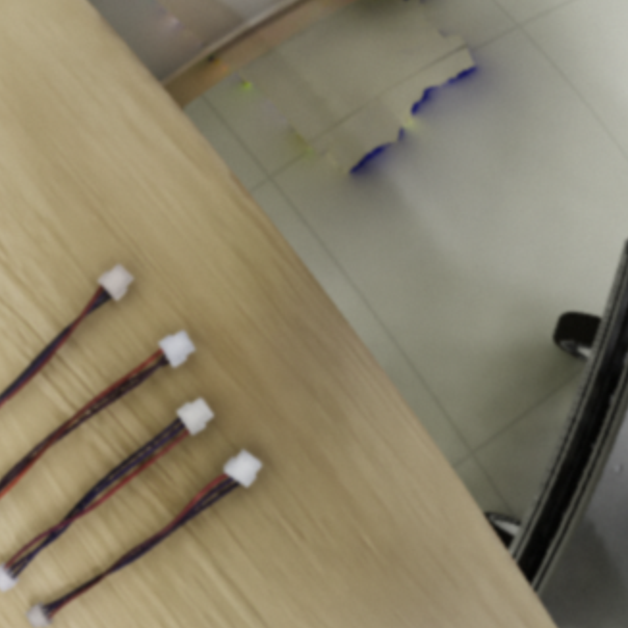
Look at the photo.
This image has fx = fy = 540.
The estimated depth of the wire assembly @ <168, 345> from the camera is 182 millimetres.
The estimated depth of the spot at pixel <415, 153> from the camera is 943 millimetres.
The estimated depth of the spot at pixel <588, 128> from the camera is 932 millimetres.
